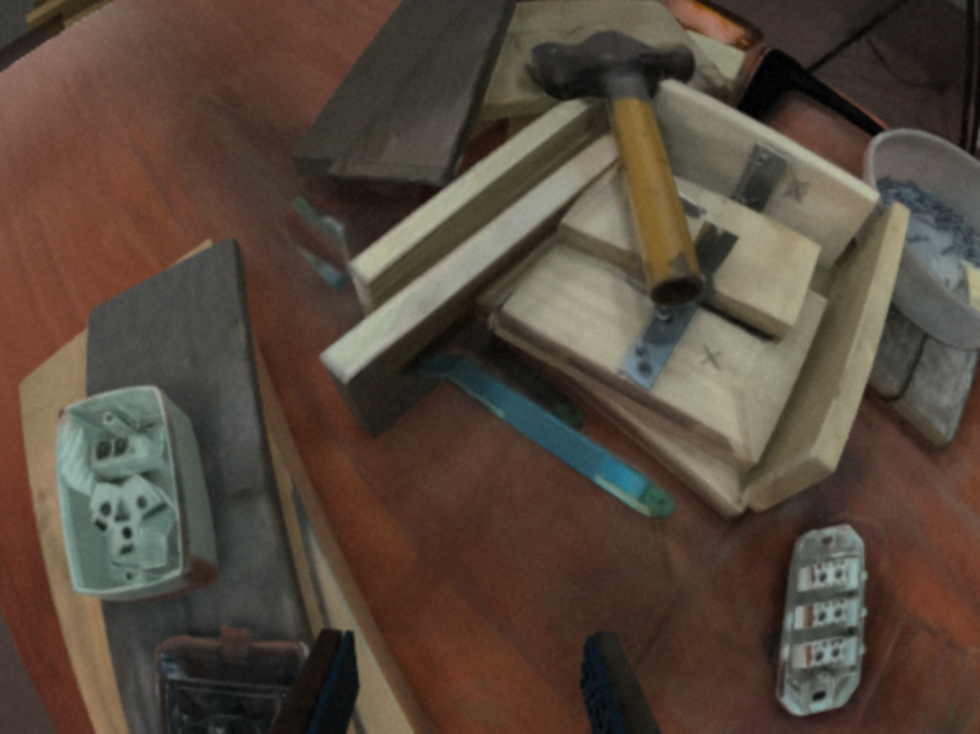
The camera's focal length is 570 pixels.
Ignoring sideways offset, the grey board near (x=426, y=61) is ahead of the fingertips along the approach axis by 23.2 cm.
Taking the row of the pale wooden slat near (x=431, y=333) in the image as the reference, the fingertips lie below it.
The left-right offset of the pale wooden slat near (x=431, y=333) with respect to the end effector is 1.9 cm to the left.
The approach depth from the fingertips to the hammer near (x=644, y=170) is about 16.7 cm.
